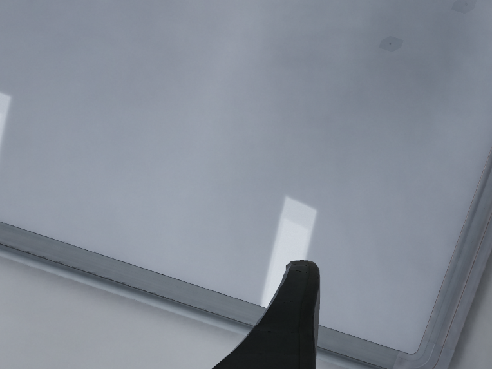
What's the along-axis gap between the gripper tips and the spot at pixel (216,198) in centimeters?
13.1 centimeters from the fingertips.
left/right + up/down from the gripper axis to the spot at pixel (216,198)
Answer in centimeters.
Shift 8.3 centimeters left and 3.5 centimeters down.
